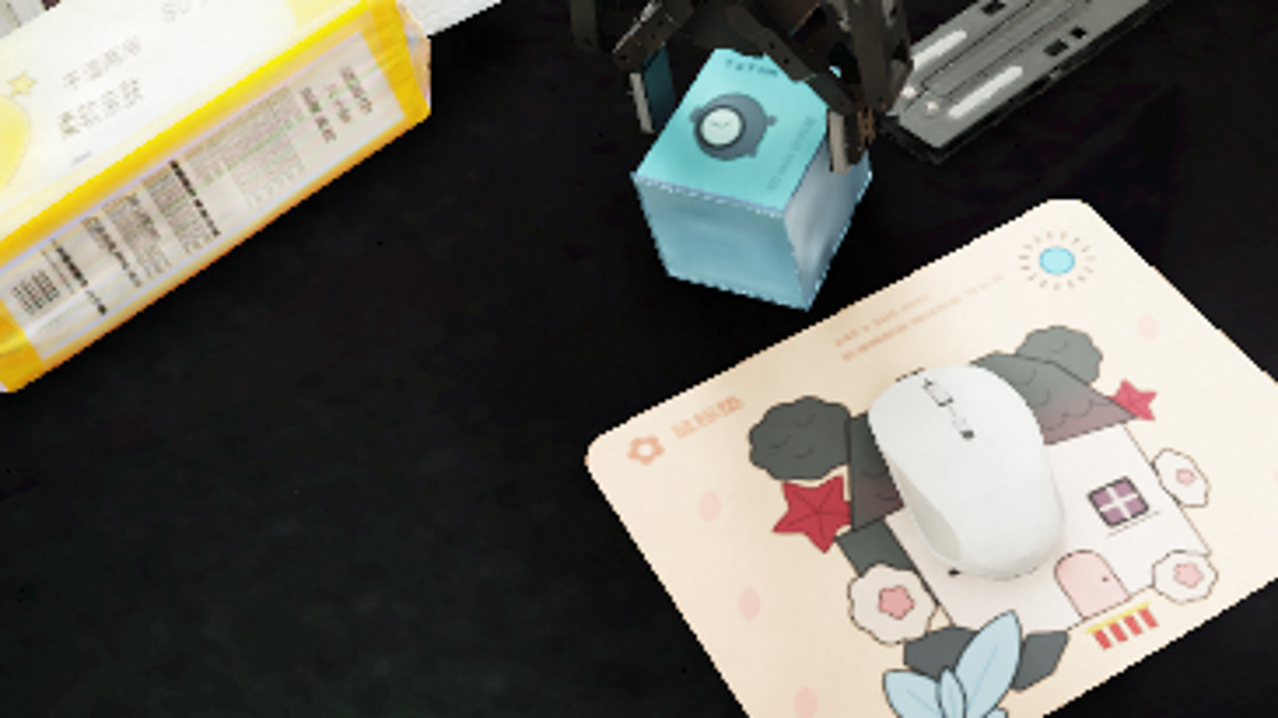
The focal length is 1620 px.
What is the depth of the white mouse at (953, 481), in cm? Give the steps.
Physical size: about 6.0 cm
Opposite edges: (903, 504), (1042, 443)
Size in pixels = sqrt((1042 - 903)^2 + (504 - 443)^2) = 152 px
Depth = focal length * physical size / size in pixels = 1620 * 6.0 / 152 = 63.9 cm
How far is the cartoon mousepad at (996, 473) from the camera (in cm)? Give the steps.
Physical size: about 25.8 cm
Opposite edges: (703, 647), (1224, 339)
Size in pixels = sqrt((1224 - 703)^2 + (647 - 339)^2) = 605 px
Depth = focal length * physical size / size in pixels = 1620 * 25.8 / 605 = 69.1 cm
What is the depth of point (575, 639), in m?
0.650
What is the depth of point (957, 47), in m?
0.802
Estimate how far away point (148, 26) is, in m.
0.792
